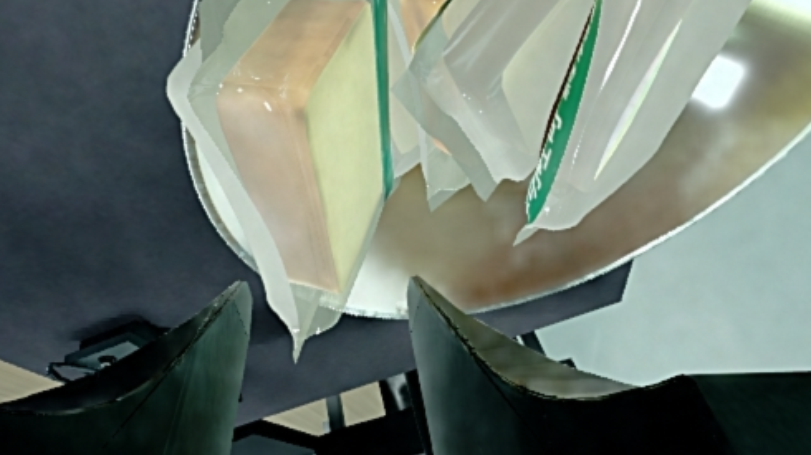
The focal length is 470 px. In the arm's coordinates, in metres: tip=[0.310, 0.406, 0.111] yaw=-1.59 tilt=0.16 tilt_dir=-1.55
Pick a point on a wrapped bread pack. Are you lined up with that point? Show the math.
Wrapped bread pack: pixel (262, 45)
Where the gripper would land: (318, 227)
Offset right in the image ≈ -0.010 m
Offset up in the image ≈ 0.060 m
Image right, in the arm's axes = (cos(yaw), sin(yaw)) = (cos(-1.59), sin(-1.59)) = (-0.019, -1.000)
Image up, in the arm's axes = (-sin(yaw), cos(yaw)) = (1.000, -0.019)
Move = offset right · image right + offset up · image up = -0.010 · (-0.019, -1.000) + 0.060 · (1.000, -0.019) = (0.060, 0.009) m
Target = tip + move = (0.310, 0.406) + (0.060, 0.009) = (0.370, 0.415) m
Distance to move = √(0.060² + 0.009²) = 0.061 m
Lined up (within 0.02 m)? 0.061 ≥ 0.02, so no
